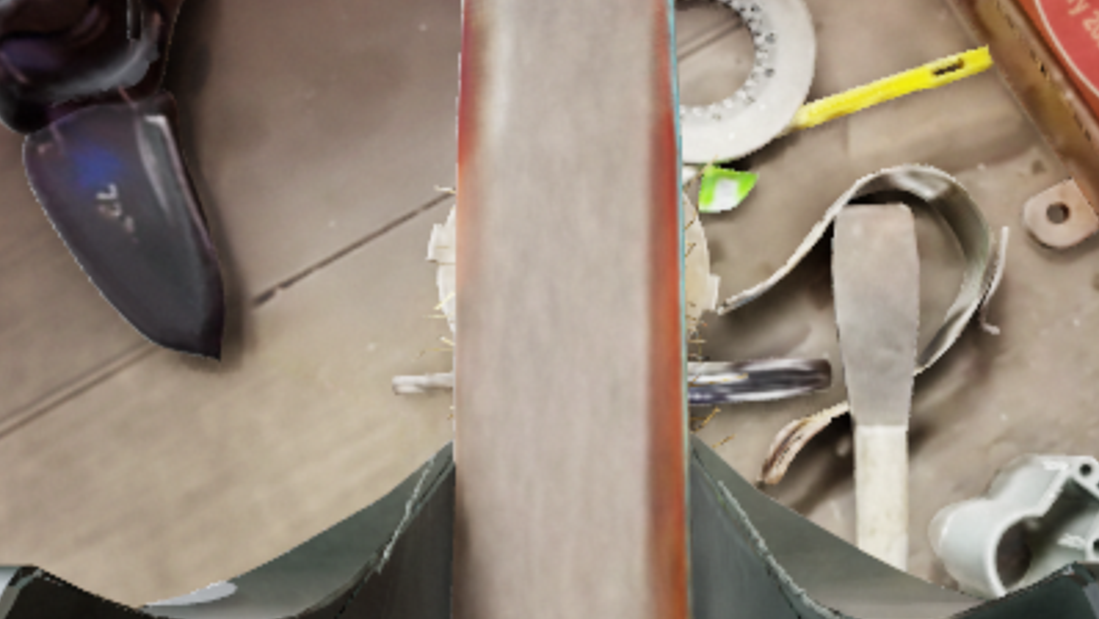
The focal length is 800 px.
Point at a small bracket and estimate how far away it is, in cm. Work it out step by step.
Pixel: (1034, 222)
Opposite edges: (1030, 237), (1087, 199)
Apparent span = √((1087 − 1030)² + (237 − 199)²) = 69 px
Real span ≈ 3.1 cm
Distance from the camera = focal length × real span ÷ apparent span = 800 × 3.1 ÷ 69 = 35.9 cm
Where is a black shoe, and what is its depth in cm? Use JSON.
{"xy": [92, 9], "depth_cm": 34.6}
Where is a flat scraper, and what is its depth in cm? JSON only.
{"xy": [882, 468], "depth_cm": 32.8}
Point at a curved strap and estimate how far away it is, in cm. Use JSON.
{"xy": [940, 194], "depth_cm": 34.7}
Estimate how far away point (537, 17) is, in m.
0.133
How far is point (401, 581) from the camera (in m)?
0.097
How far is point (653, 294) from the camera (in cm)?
12.9
